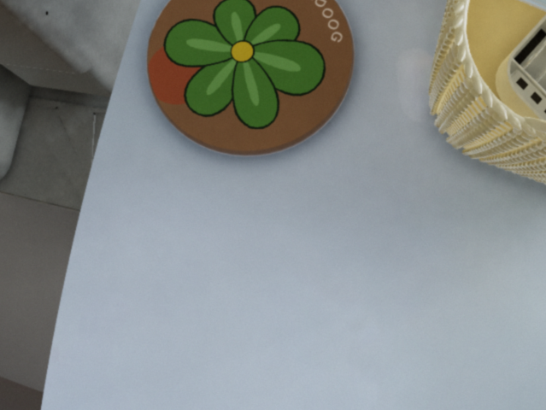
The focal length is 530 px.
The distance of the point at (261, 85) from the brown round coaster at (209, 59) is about 2.8 cm.
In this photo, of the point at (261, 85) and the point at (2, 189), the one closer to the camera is the point at (261, 85).
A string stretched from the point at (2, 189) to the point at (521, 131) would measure 77.4 cm.
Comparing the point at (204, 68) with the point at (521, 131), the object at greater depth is the point at (204, 68).
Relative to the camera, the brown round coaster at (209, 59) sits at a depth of 23.6 cm.
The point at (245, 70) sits 23.4 cm from the camera.
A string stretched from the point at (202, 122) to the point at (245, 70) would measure 3.1 cm.
